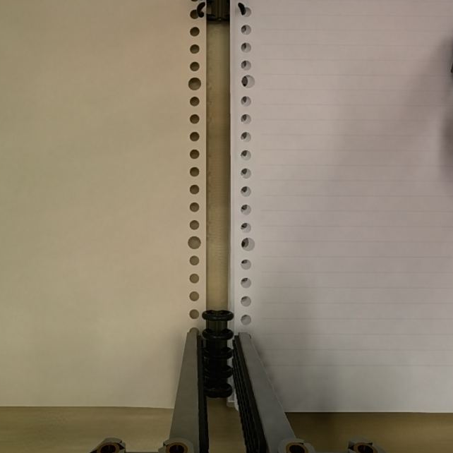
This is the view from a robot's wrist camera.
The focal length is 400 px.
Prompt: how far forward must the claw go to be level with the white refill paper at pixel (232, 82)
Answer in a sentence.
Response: The remaining forward travel before the fingers are even with the white refill paper at pixel (232, 82) is 47 millimetres.

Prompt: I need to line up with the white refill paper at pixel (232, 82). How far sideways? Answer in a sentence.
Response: Taken left-right from the claw, the white refill paper at pixel (232, 82) is located 9 millimetres to the right.

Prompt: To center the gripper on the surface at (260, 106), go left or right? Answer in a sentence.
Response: Relative to my fingers, the surface at (260, 106) is on my right.

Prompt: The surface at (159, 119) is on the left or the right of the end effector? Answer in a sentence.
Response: The side of the gripper that the surface at (159, 119) is on is the left.

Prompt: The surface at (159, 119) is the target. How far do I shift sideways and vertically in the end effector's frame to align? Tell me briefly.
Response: Move 30 millimetres to the left and 113 millimetres up.

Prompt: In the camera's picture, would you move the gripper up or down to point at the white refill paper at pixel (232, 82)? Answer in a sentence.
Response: From the wrist cam's viewpoint, getting the tool on the white refill paper at pixel (232, 82) means going up.

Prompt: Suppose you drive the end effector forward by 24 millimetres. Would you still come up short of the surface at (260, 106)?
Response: yep

